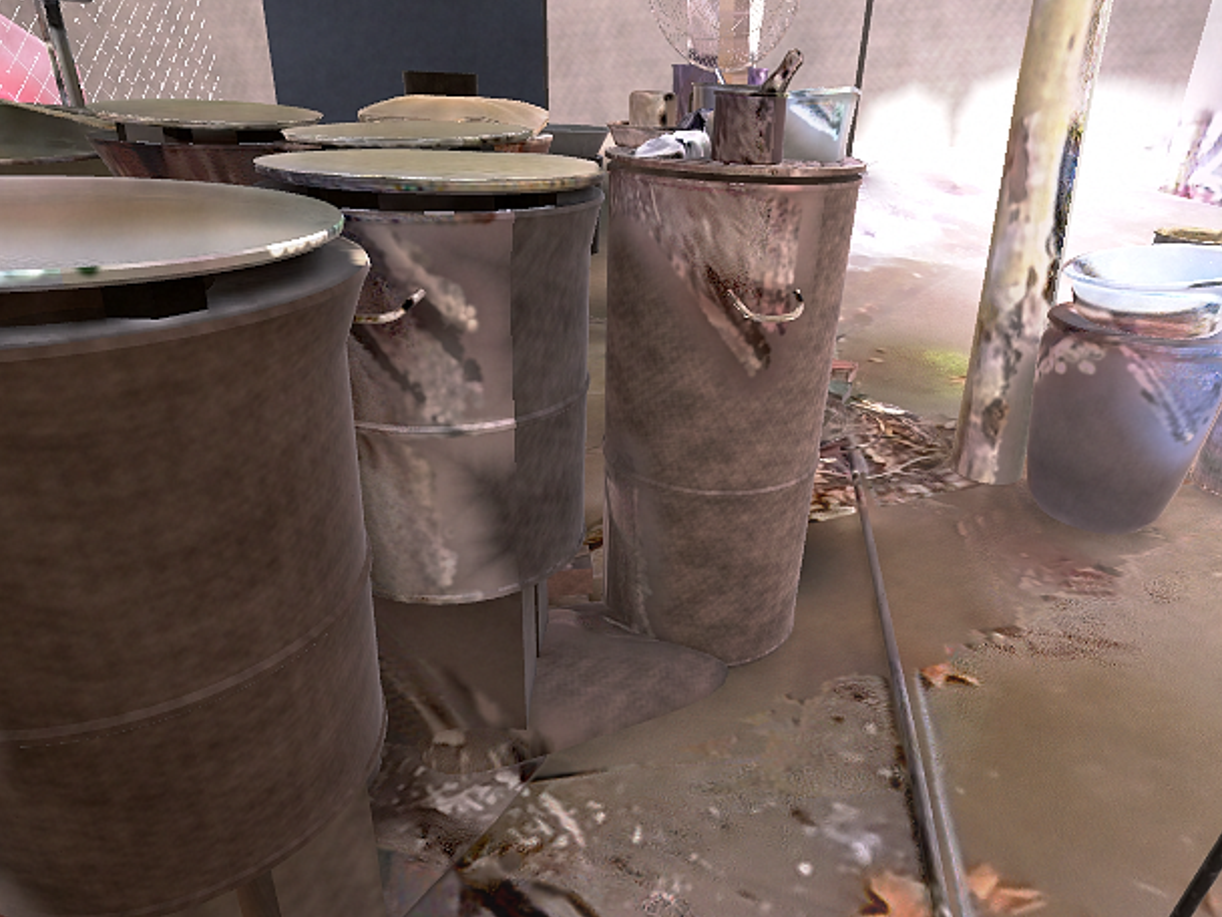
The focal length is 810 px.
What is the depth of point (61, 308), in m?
0.66
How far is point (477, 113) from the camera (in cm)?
165.6
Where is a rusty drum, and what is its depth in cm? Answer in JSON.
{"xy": [714, 324], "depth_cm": 111.1}
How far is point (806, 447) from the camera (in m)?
1.26
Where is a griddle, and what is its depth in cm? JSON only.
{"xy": [175, 238], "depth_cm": 50.2}
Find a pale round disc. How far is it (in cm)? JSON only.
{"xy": [193, 109], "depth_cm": 150.5}
